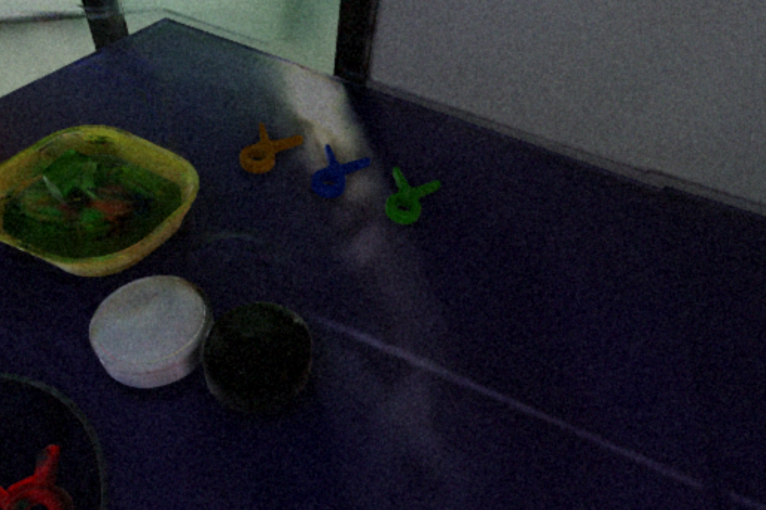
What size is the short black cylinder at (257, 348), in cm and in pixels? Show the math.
Physical size ≈ 14.1 cm
Edge pixels: (257, 301), (257, 413)
Size in the image = 413 - 301 = 112 px
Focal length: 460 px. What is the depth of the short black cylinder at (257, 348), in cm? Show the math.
Distance from the camera = focal length * physical size / size in the image = 460 * 14.1 / 112 = 57.9 cm
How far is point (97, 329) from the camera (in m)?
0.565
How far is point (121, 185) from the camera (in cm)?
67.8
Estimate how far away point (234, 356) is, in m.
0.570
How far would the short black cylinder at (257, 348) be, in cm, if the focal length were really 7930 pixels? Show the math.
Distance from the camera = focal length * physical size / size in the image = 7930 * 14.1 / 112 = 998.3 cm
